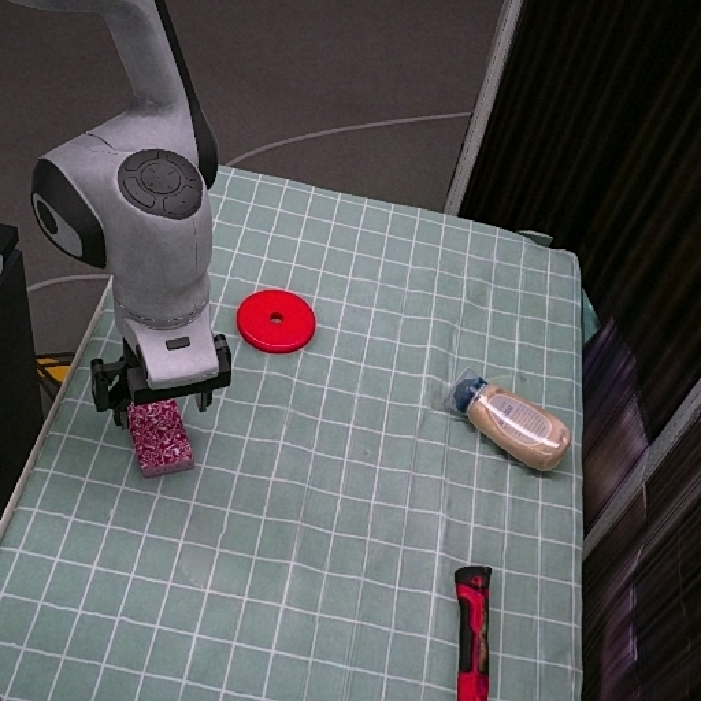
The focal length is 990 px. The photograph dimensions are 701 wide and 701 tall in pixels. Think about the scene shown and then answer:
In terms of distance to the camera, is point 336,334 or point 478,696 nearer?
point 478,696

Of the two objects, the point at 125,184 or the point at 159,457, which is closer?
the point at 125,184

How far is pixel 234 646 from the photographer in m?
0.98

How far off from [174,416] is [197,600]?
0.21 metres

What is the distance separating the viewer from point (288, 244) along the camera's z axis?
1.33 m

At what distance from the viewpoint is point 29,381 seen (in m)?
1.42

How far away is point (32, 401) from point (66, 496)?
0.45 metres

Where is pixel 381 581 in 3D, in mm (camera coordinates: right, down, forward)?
(32, 243, 1046)

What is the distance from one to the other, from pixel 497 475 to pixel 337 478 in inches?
7.47

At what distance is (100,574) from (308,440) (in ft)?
0.91

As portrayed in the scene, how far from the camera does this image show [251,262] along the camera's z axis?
130.3 cm

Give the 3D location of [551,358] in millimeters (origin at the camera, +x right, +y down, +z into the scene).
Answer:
(259, 10, 1283)

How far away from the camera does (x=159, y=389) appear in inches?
35.34

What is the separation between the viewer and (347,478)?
3.676 ft

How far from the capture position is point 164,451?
108.4cm

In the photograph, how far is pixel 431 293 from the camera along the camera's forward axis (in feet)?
4.32

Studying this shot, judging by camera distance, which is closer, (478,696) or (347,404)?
(478,696)
